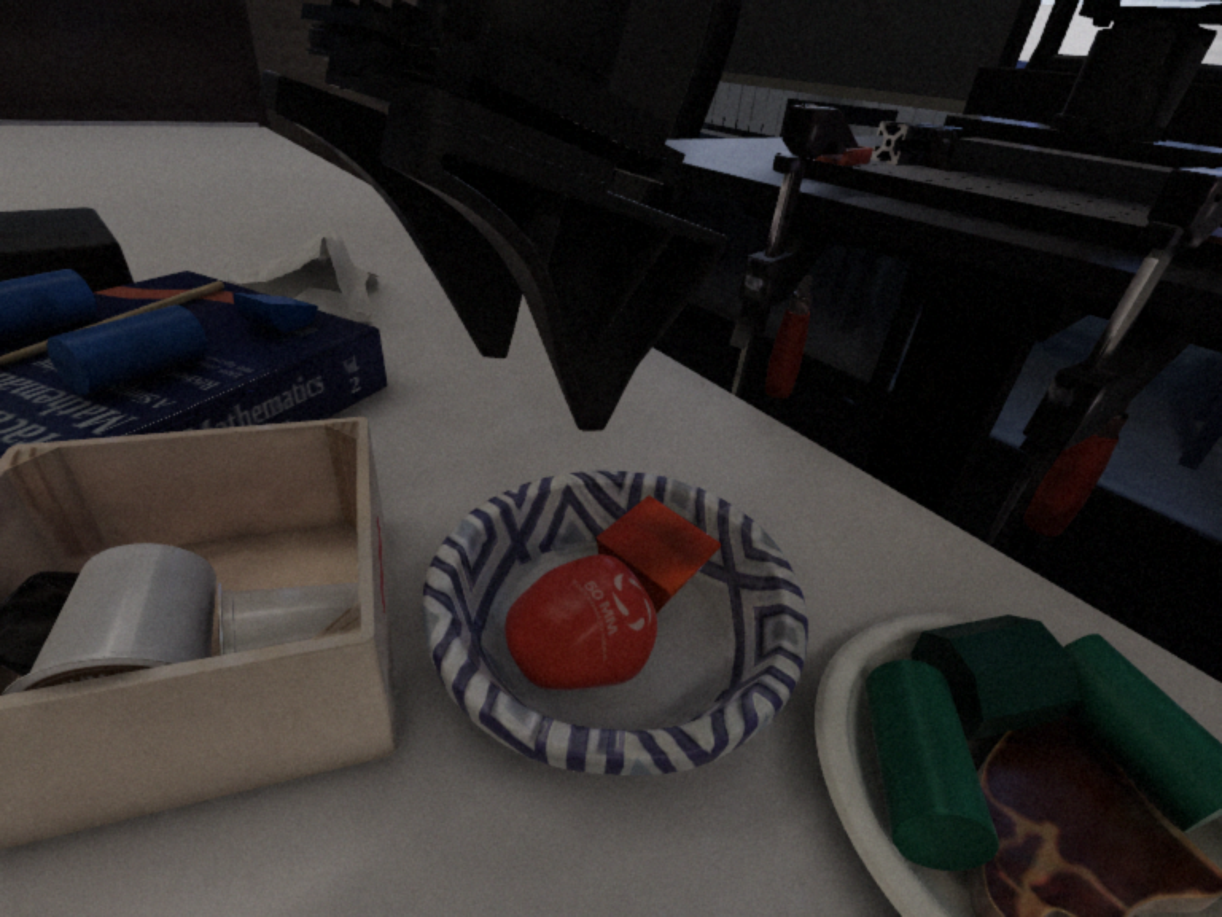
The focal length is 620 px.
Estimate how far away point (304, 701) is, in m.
0.186
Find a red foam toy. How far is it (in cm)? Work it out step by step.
Location: (562, 608)
Edges: (515, 662), (649, 595)
Size in the image = √((649 - 515)² + (662 - 595)²) = 150 px
Physical size ≈ 5.5 cm
Depth = focal length · physical size / size in the image = 620 · 5.5 / 150 = 22.7 cm
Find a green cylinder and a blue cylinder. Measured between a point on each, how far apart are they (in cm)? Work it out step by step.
Green cylinder: pixel (1122, 694), depth ≈ 21.9 cm
Blue cylinder: pixel (126, 360), depth ≈ 30.6 cm
Difference in the image plane ≈ 44.2 cm
Depth difference = 30.6 - 21.9 = 8.7 cm
Straight-line distance = √(difference in the image plane² + depth difference²) = √(44.2² + 8.7²) = 45.0 cm
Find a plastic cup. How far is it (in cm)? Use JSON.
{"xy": [159, 585], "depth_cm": 18.7}
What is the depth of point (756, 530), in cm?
27.4
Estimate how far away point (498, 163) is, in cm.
13.1
